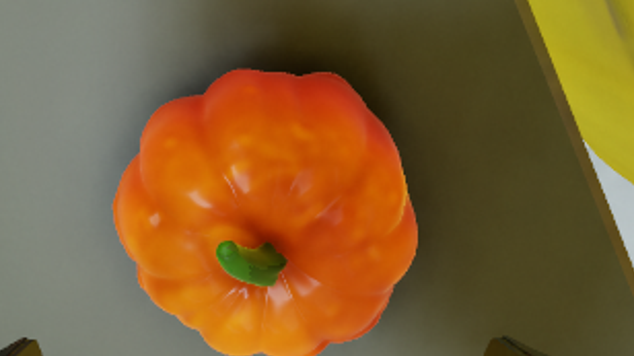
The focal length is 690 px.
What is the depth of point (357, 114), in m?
0.175
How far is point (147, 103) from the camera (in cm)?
20.0
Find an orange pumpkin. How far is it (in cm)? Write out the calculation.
Location: (278, 212)
Opposite edges: (138, 275), (399, 156)
Size in the image = sqrt((399 - 138)^2 + (275 - 156)^2) = 287 px
Actual size ≈ 7.5 cm
Distance = focal length * actual size / size in the image = 690 * 7.5 / 287 = 18.0 cm
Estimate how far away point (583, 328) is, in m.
0.226
